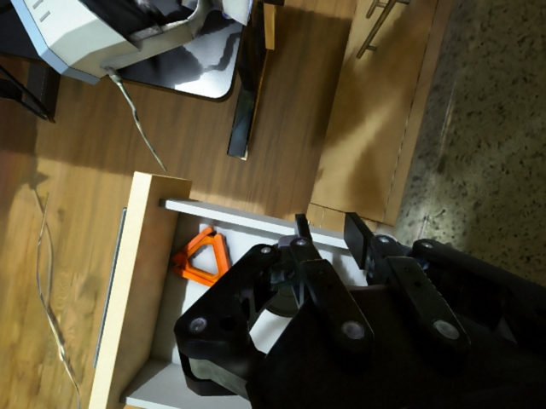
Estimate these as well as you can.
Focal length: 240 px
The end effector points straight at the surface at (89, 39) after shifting 21.5 centimetres left and 14.2 centimetres up.
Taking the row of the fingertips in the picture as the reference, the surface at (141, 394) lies below it.
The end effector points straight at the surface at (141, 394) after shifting 19.6 centimetres left and 24.2 centimetres down.
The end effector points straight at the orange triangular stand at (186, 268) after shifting 15.5 centimetres left and 12.4 centimetres down.
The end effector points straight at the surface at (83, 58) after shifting 23.0 centimetres left and 12.7 centimetres up.
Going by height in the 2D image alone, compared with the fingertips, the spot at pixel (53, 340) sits lower.
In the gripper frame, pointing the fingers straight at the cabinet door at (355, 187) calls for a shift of 12.0 centimetres right and 5.5 centimetres down.
